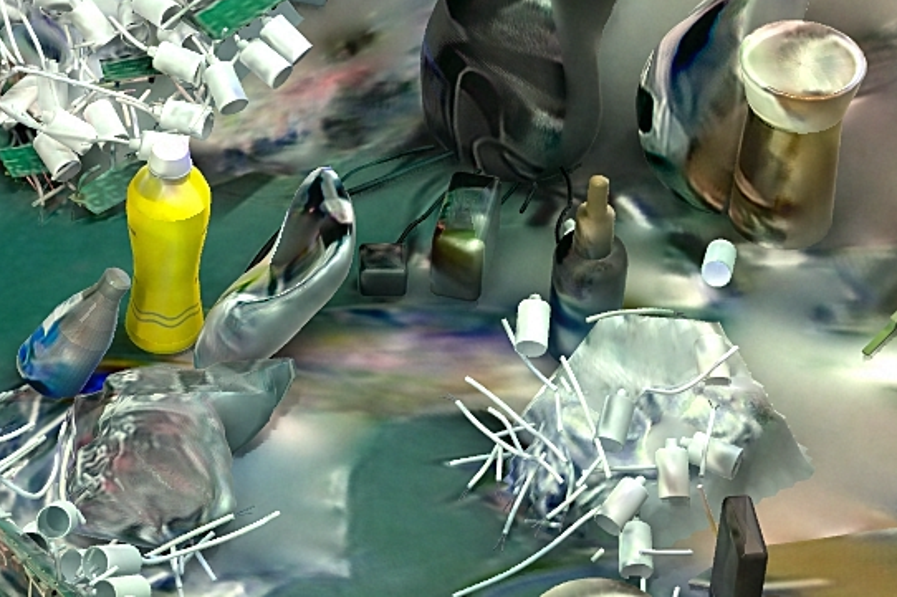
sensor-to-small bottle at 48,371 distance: 281 cm
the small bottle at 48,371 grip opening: 6 cm
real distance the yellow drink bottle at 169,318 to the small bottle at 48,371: 11 cm
